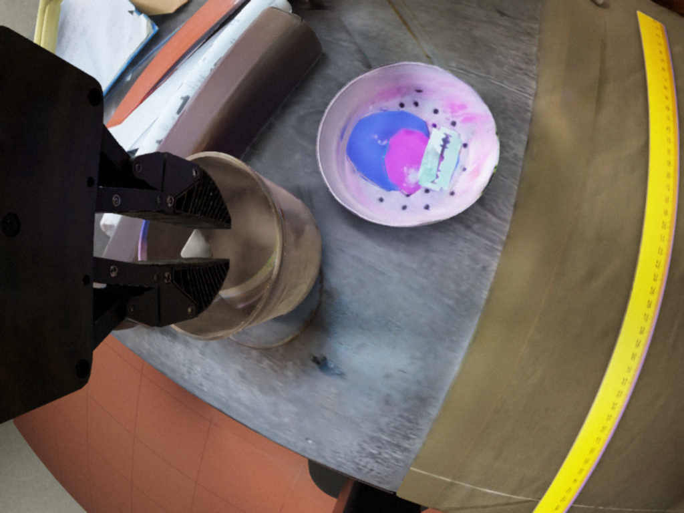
<question>What's the depth to the pink dish at 473,178?
1) 41 cm
2) 85 cm
3) 19 cm
4) 9 cm</question>
<answer>3) 19 cm</answer>
<question>What's the depth to the reddish-orange strip at 169,55?
1) 88 cm
2) 25 cm
3) 47 cm</question>
<answer>2) 25 cm</answer>
<question>What's the depth to the razor blade at 449,148?
1) 20 cm
2) 45 cm</question>
<answer>1) 20 cm</answer>
